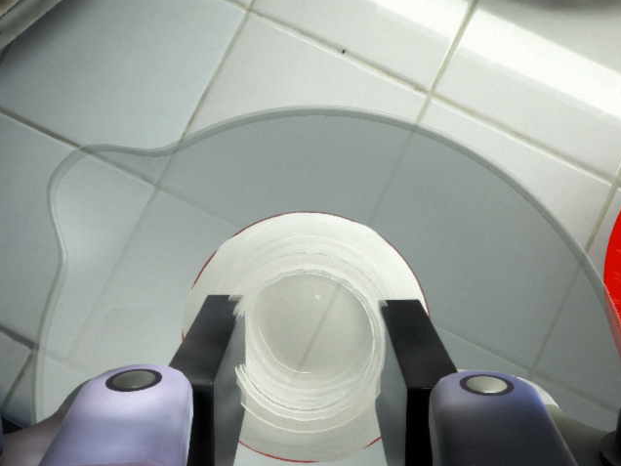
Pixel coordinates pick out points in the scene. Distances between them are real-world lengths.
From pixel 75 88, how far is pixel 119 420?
13.01 inches

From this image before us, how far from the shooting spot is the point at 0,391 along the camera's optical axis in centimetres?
33.9

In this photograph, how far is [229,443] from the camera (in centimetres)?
9.5

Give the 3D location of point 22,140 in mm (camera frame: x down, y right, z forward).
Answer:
(-51, -157, 355)

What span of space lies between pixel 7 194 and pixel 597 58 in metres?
0.33

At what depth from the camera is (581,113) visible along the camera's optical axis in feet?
1.17

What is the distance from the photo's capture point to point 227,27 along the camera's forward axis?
0.36 m

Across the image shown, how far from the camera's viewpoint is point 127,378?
0.07 metres

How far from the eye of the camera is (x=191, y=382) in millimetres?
78

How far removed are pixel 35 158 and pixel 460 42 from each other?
0.24 m

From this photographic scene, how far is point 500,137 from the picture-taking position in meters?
0.35

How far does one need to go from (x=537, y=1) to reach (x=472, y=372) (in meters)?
0.34

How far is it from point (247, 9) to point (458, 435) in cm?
33.9

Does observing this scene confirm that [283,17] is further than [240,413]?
Yes

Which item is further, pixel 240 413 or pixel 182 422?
pixel 240 413

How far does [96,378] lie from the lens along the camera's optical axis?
7.2 centimetres

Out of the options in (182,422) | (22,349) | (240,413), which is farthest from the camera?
(22,349)

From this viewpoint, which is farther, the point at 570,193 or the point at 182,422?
the point at 570,193

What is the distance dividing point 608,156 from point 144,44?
10.33 inches

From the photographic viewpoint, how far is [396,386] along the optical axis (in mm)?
88

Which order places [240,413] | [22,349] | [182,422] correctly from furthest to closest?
[22,349] > [240,413] > [182,422]

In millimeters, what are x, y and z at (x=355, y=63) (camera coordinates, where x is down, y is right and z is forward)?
(-93, 25, 360)

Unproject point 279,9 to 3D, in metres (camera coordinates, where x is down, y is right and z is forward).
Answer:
(-0.125, -0.017, 0.363)
